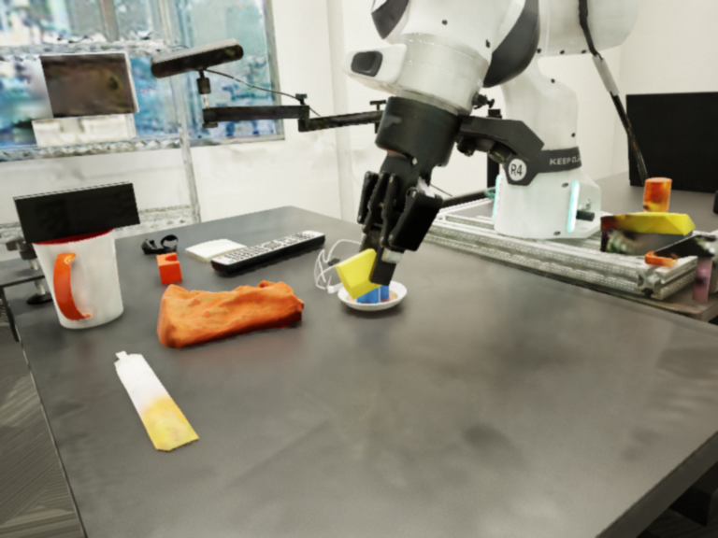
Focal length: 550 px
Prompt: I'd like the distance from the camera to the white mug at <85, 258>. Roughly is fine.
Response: 25 in.

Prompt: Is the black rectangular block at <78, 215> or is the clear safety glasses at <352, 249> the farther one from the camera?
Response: The clear safety glasses.

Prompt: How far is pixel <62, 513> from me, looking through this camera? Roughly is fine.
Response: 61 in.

